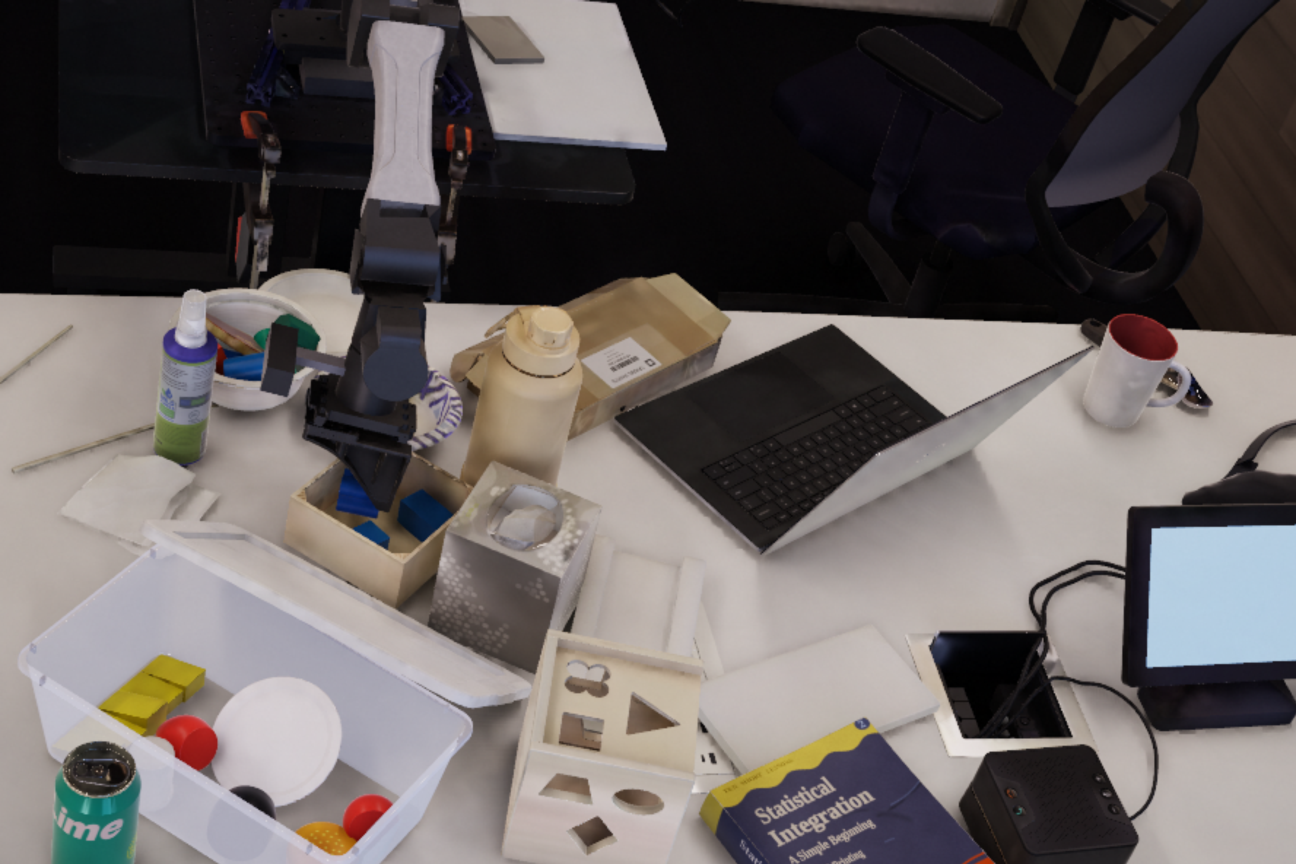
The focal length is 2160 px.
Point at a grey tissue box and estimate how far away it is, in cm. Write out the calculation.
Position in the image: (496, 606)
Edges: (477, 650), (546, 483)
Size in the image = √((546 - 477)² + (650 - 483)²) = 181 px
Actual size ≈ 16.8 cm
Distance = focal length · actual size / size in the image = 2160 · 16.8 / 181 = 200.5 cm
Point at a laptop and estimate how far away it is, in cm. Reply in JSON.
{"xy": [793, 444], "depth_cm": 231.7}
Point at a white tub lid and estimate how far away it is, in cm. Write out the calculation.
Position in the image: (362, 613)
Edges: (170, 519), (510, 702)
Size in the image = √((510 - 170)² + (702 - 519)²) = 386 px
Actual size ≈ 34.4 cm
Distance = focal length · actual size / size in the image = 2160 · 34.4 / 386 = 192.5 cm
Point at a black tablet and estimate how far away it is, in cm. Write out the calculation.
Position in the image: (1217, 663)
Edges: (1239, 503), (1239, 726)
Size in the image = 726 - 503 = 223 px
Actual size ≈ 22.7 cm
Distance = focal length · actual size / size in the image = 2160 · 22.7 / 223 = 219.9 cm
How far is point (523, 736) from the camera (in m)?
1.88
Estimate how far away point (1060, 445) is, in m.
2.45
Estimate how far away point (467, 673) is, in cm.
189.9
